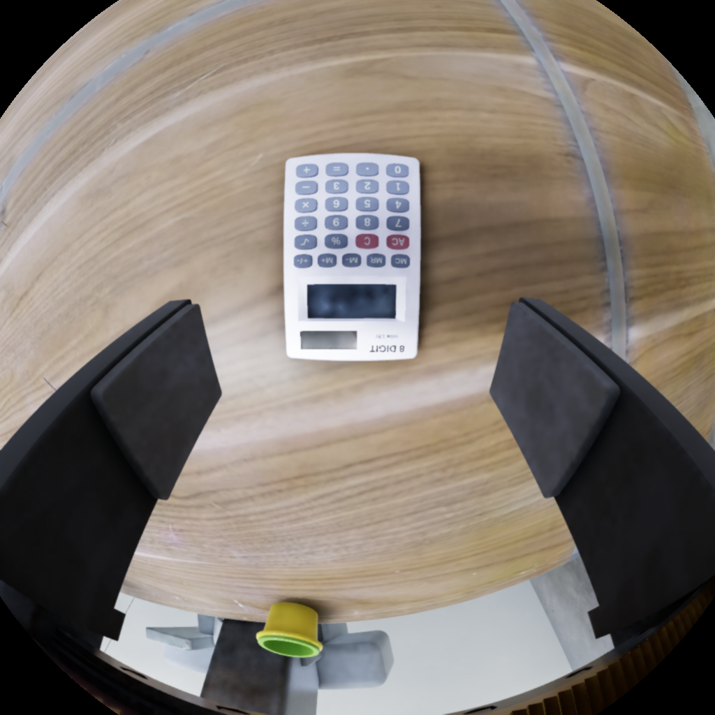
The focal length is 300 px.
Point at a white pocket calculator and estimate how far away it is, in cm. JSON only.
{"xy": [343, 283], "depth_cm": 11.5}
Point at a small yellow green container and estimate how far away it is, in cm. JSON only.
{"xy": [279, 623], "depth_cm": 16.1}
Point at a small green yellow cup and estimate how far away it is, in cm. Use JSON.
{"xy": [268, 644], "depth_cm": 15.8}
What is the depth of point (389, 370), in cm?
13.2
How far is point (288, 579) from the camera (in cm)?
17.4
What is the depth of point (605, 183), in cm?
10.4
